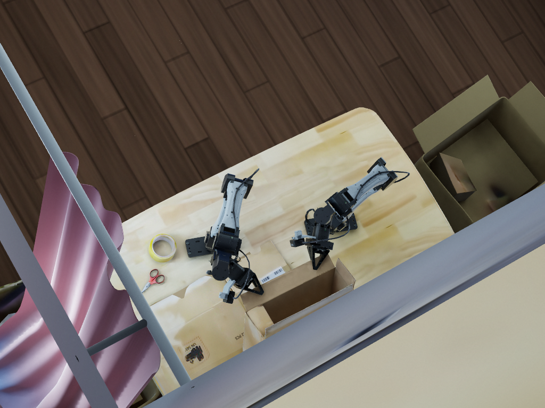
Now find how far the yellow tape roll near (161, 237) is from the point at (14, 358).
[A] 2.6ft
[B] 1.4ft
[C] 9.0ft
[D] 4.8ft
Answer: A
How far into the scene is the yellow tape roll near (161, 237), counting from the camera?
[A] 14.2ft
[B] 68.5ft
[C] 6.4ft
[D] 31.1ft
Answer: A
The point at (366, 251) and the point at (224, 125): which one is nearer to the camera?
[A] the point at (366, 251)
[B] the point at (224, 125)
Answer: A
